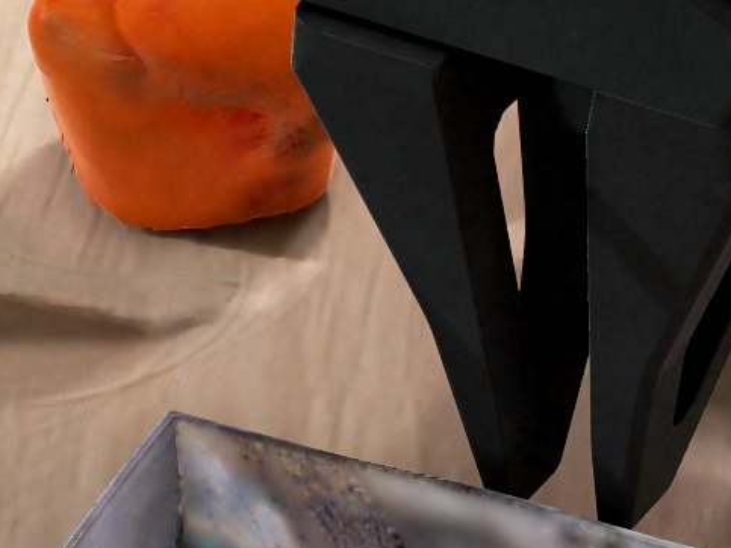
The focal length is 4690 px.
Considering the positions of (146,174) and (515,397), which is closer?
(515,397)

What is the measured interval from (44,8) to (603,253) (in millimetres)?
117

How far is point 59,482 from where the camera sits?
0.605 m

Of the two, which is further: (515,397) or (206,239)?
(206,239)

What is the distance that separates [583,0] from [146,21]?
11.9cm

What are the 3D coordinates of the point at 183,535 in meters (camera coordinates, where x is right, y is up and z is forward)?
(-0.023, -0.033, 0.589)

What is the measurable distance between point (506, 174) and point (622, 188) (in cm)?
13.3

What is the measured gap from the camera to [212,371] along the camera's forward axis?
0.621 meters

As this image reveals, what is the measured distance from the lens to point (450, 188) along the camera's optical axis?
1.735 feet

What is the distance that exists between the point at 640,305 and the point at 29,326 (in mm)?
123

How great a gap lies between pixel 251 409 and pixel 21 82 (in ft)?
0.256

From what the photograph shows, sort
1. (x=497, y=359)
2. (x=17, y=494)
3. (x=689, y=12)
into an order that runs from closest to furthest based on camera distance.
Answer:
1. (x=689, y=12)
2. (x=497, y=359)
3. (x=17, y=494)

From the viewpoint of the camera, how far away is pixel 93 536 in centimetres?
56.2

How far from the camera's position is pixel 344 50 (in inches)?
20.51

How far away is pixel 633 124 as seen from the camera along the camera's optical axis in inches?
20.11

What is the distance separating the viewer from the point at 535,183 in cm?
57.1

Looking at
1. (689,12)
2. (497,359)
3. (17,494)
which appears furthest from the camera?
(17,494)

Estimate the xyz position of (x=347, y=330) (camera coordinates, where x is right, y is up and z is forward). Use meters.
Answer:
(-0.002, -0.008, 0.627)

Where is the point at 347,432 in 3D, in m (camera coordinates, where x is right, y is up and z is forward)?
(-0.002, -0.021, 0.611)

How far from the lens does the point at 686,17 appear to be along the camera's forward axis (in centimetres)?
50.5

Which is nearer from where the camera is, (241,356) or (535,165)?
(535,165)

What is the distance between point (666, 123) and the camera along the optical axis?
1.669 feet

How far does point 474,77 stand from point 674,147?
2.8 centimetres
